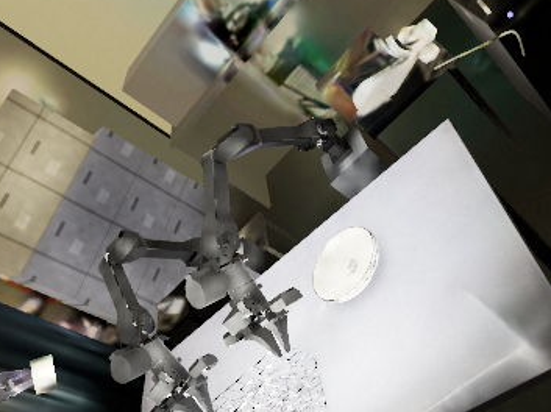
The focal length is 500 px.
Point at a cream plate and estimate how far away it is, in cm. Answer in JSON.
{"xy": [330, 277], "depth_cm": 111.8}
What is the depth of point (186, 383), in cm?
105.8
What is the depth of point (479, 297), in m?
0.827
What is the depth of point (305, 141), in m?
1.252
